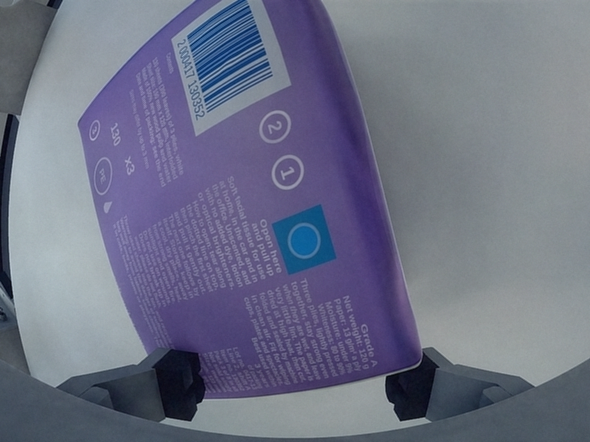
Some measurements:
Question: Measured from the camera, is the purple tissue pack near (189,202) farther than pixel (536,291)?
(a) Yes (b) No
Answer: b

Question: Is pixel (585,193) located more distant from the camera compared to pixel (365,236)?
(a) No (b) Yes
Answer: b

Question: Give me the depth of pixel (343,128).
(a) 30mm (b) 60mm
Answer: b

